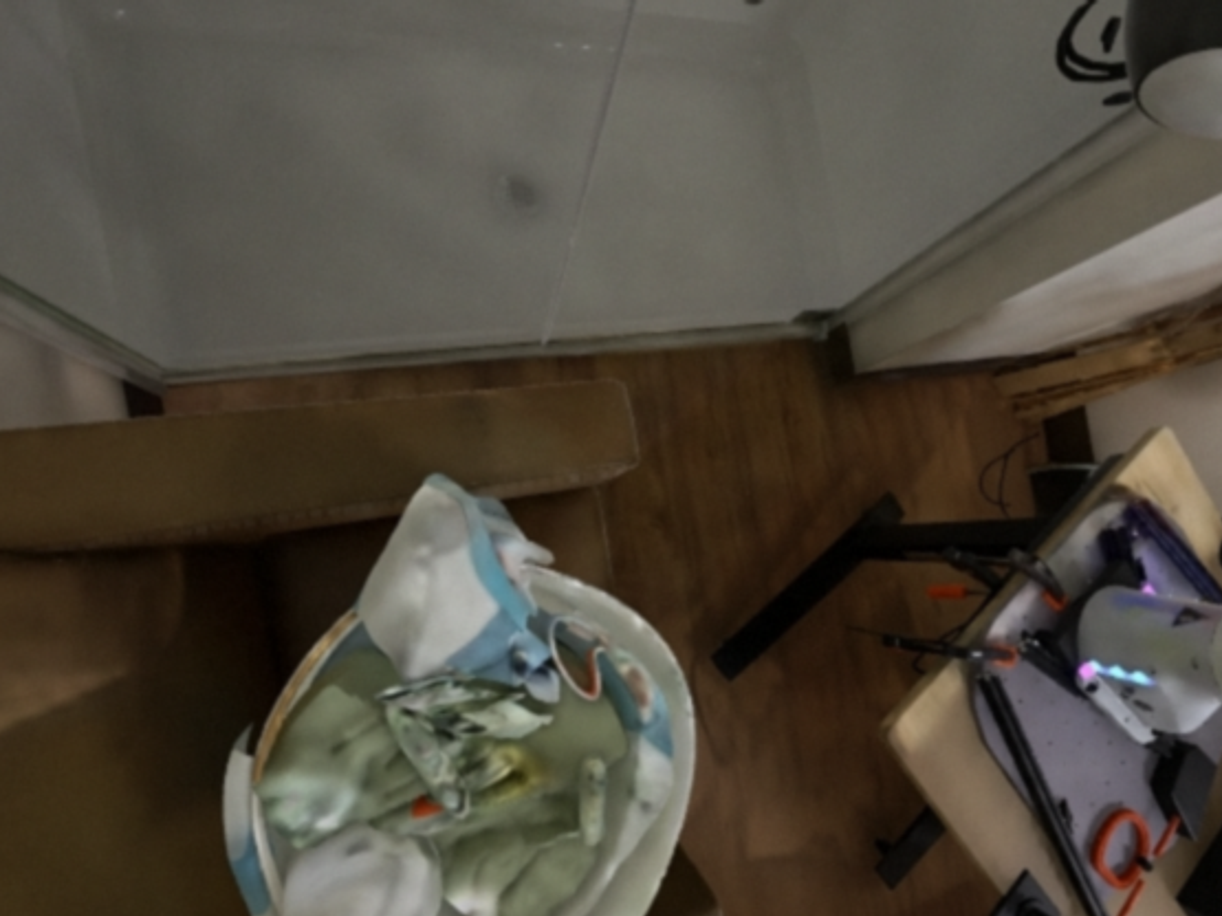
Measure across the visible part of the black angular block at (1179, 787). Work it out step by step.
Actual span ≈ 8.4 cm
Edge pixels: (1149, 779), (1208, 796)
Apparent span = sqrt((1208 - 1149)^2 + (796 - 779)^2) = 61 px
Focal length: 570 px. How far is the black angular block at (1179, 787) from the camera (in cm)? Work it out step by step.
Distance = focal length * actual span / apparent span = 570 * 8.4 / 61 = 78.5 cm
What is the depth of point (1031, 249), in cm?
100.0
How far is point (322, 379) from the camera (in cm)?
122.0
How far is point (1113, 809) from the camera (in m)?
0.818
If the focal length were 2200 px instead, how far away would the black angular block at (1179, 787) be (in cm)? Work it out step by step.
Distance = focal length * actual span / apparent span = 2200 * 8.4 / 61 = 303.0 cm
